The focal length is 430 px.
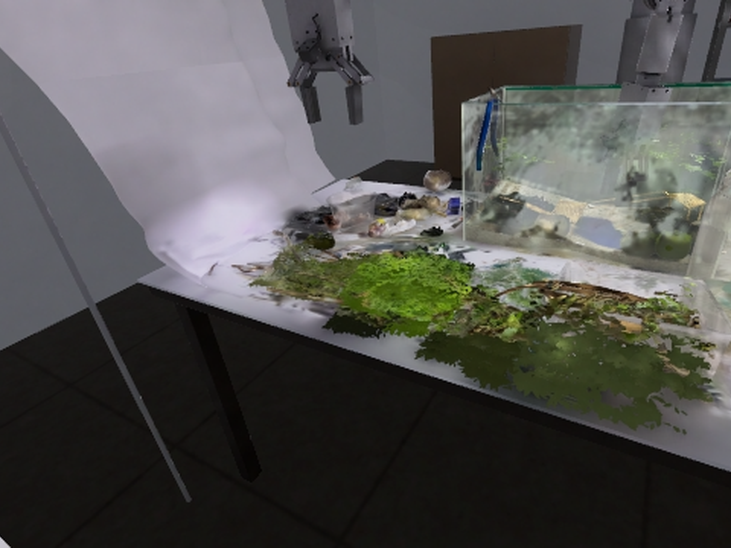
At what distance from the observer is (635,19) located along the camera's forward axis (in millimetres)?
921

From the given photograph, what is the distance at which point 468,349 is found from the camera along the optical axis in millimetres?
543

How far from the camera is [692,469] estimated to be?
412mm

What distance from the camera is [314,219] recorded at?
1.055 meters

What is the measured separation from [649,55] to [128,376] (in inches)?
45.44

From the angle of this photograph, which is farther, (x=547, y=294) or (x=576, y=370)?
(x=547, y=294)

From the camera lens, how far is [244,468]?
1.130 meters

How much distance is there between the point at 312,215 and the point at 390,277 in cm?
42.7

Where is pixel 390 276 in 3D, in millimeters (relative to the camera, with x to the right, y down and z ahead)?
(43, 4, 695)

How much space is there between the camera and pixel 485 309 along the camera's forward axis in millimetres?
614

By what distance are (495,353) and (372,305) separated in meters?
0.220

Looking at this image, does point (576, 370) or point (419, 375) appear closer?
point (576, 370)

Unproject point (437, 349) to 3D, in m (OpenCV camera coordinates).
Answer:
(0.096, 0.099, 0.553)

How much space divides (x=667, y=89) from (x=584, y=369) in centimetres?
53.3

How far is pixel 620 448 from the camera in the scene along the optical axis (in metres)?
0.448

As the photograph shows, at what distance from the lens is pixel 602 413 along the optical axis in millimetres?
427

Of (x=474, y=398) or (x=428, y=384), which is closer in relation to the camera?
(x=474, y=398)
